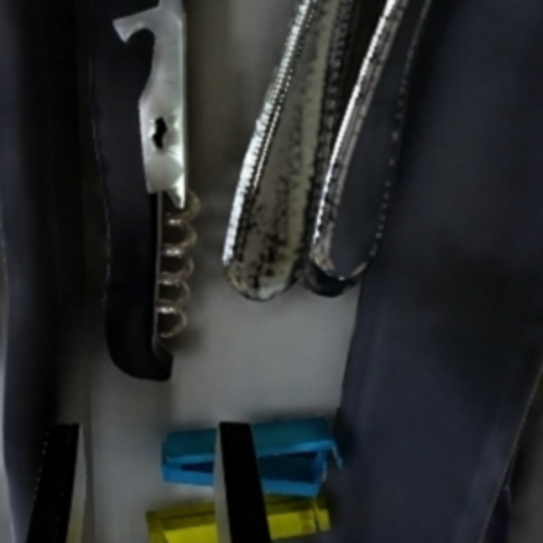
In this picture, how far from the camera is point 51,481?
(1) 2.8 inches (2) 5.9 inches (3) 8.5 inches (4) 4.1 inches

4

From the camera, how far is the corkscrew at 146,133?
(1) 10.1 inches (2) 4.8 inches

2

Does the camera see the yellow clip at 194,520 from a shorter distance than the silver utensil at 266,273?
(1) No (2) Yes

1

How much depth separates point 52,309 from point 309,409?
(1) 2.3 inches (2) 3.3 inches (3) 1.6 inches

1

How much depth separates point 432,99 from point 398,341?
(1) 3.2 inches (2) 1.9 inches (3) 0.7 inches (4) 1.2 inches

4

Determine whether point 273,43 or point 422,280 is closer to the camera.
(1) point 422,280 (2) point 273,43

2

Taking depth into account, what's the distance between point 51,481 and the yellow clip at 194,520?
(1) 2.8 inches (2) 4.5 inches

2

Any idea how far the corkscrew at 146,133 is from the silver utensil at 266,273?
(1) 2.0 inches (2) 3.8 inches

1

